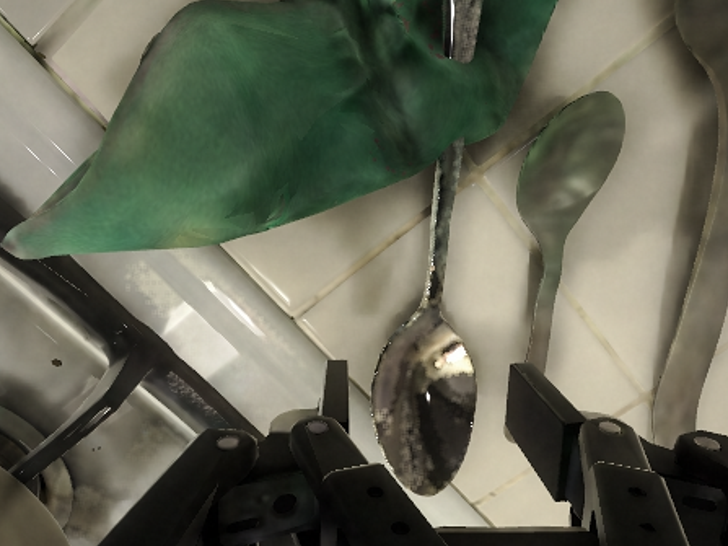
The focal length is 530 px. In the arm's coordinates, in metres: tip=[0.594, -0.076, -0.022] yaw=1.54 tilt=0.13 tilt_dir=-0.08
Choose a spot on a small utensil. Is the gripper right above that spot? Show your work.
Small utensil: at (588, 142)
Spot straight below the gripper: (414, 345)
Gap right in the image ~ 0.046 m
Gap up in the image ~ 0.074 m
Image right, in the arm's axes = (cos(yaw), sin(yaw)) = (cos(1.54), sin(1.54)) = (0.031, 1.000)
Image up, in the arm's axes = (-sin(yaw), cos(yaw)) = (-1.000, 0.031)
Move = gap right * image right + gap up * image up = 0.046 * (0.031, 1.000) + 0.074 * (-1.000, 0.031) = (-0.073, 0.048) m
Goal = tip + move = (0.594, -0.076) + (-0.073, 0.048) = (0.521, -0.028) m
Distance to move = sqrt((-0.073)**2 + 0.048**2) = 0.087 m
Lined up (within 0.02 m)? 0.087 >= 0.02, so no
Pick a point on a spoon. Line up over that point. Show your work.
Spoon: at (434, 395)
Spot straight below the gripper: (414, 345)
Gap right in the image ~ 0.009 m
Gap up in the image ~ -0.020 m
Image right, in the arm's axes = (cos(yaw), sin(yaw)) = (cos(1.54), sin(1.54)) = (0.031, 1.000)
Image up, in the arm's axes = (-sin(yaw), cos(yaw)) = (-1.000, 0.031)
Move = gap right * image right + gap up * image up = 0.009 * (0.031, 1.000) + (-0.020) * (-1.000, 0.031) = (0.020, 0.008) m
Goal = tip + move = (0.594, -0.076) + (0.020, 0.008) = (0.614, -0.068) m
Distance to move = sqrt(0.020**2 + 0.008**2) = 0.022 m
Already lined up (within 0.02 m)? 0.022 >= 0.02, so no
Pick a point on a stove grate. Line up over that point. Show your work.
Stove grate: at (175, 378)
Spot straight below the gripper: (414, 345)
Gap right in the image ~ -0.088 m
Gap up in the image ~ -0.020 m
Image right, in the arm's axes = (cos(yaw), sin(yaw)) = (cos(1.54), sin(1.54)) = (0.031, 1.000)
Image up, in the arm's axes = (-sin(yaw), cos(yaw)) = (-1.000, 0.031)
Move = gap right * image right + gap up * image up = -0.088 * (0.031, 1.000) + (-0.020) * (-1.000, 0.031) = (0.017, -0.089) m
Goal = tip + move = (0.594, -0.076) + (0.017, -0.089) = (0.611, -0.165) m
Distance to move = sqrt(0.017**2 + (-0.089)**2) = 0.091 m
Already lined up (within 0.02 m)? 0.091 >= 0.02, so no
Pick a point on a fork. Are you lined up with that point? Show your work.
Fork: at (714, 12)
Spot straight below the gripper: (414, 345)
Gap right in the image ~ 0.079 m
Gap up in the image ~ 0.111 m
Image right, in the arm's axes = (cos(yaw), sin(yaw)) = (cos(1.54), sin(1.54)) = (0.031, 1.000)
Image up, in the arm's axes = (-sin(yaw), cos(yaw)) = (-1.000, 0.031)
Move = gap right * image right + gap up * image up = 0.079 * (0.031, 1.000) + 0.111 * (-1.000, 0.031) = (-0.109, 0.082) m
Goal = tip + move = (0.594, -0.076) + (-0.109, 0.082) = (0.485, 0.006) m
Distance to move = sqrt((-0.109)**2 + 0.082**2) = 0.136 m
Lined up (within 0.02 m)? 0.136 >= 0.02, so no
